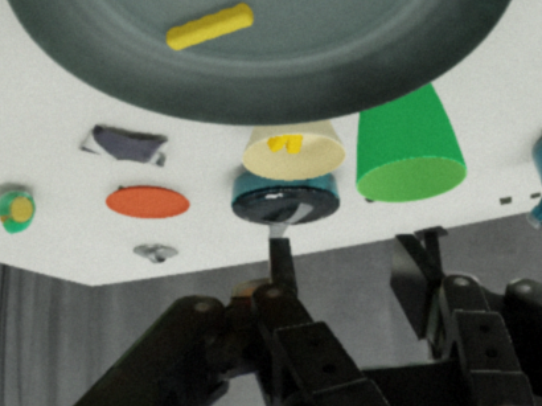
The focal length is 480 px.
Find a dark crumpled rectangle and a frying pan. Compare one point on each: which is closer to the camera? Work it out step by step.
Dark crumpled rectangle: at (147, 154), depth ≈ 42.6 cm
Frying pan: at (271, 208), depth ≈ 47.8 cm
Comparison: 42.6 < 47.8
Answer: dark crumpled rectangle
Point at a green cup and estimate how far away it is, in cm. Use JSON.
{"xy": [417, 168], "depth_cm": 34.7}
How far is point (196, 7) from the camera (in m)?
0.251
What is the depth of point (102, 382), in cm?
8.8
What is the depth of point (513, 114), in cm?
37.2
